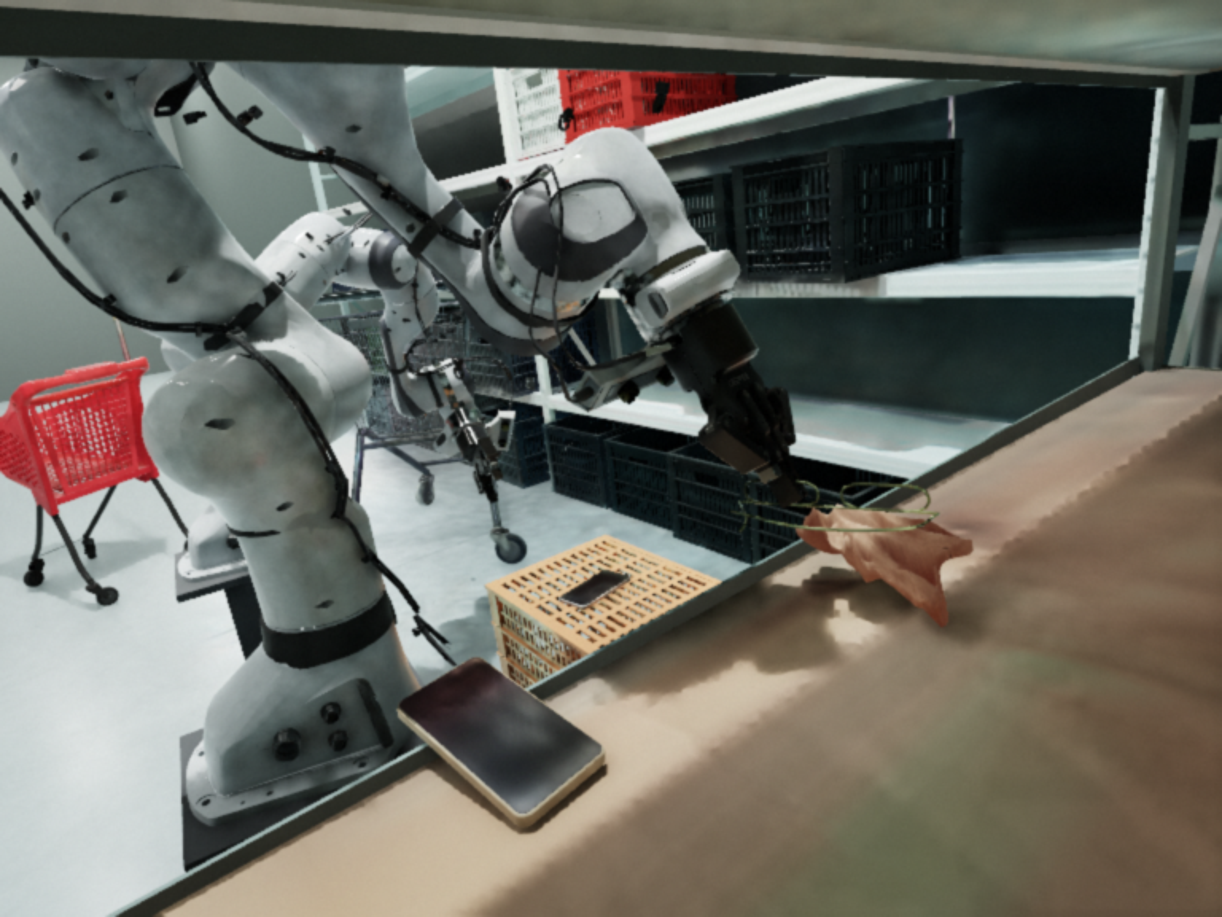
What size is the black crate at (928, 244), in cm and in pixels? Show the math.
Actual span ≈ 54.6 cm
Edges: (735, 221), (961, 205)
Apparent span = √((961 - 735)² + (221 - 205)²) = 227 px
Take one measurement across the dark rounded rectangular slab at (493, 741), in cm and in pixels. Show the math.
Actual span ≈ 7.5 cm
Edges: (463, 775), (534, 697)
Apparent span = √((534 - 463)² + (775 - 697)²) = 105 px
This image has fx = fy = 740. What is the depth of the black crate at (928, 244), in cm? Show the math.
Distance from the camera = focal length × actual span / apparent span = 740 × 54.6 / 227 = 178.0 cm
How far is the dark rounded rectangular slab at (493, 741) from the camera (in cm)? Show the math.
Distance from the camera = focal length × actual span / apparent span = 740 × 7.5 / 105 = 52.9 cm
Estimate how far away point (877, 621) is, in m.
0.617
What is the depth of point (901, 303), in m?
2.123
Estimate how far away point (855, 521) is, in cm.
64.4
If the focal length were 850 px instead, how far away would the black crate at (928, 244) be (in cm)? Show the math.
Distance from the camera = focal length × actual span / apparent span = 850 × 54.6 / 227 = 204.4 cm
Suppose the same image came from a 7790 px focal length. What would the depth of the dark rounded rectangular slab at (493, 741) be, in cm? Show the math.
Distance from the camera = focal length × actual span / apparent span = 7790 × 7.5 / 105 = 556.4 cm
